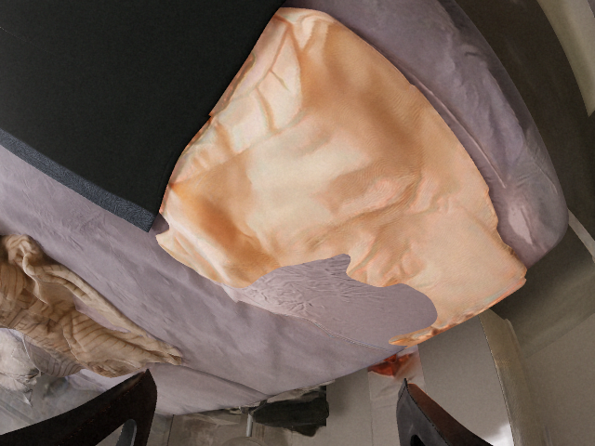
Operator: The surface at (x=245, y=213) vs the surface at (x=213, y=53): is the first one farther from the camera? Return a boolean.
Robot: True
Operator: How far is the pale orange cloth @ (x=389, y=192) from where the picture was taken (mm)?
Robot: 260 mm
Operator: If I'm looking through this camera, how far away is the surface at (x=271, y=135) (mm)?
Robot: 224 mm
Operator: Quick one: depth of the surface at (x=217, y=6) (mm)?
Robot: 151 mm
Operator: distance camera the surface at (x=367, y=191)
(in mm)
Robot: 259 mm
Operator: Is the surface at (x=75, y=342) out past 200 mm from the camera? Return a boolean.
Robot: True
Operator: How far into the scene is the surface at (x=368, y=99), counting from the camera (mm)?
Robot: 198 mm
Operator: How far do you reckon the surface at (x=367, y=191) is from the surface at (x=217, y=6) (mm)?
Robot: 209 mm
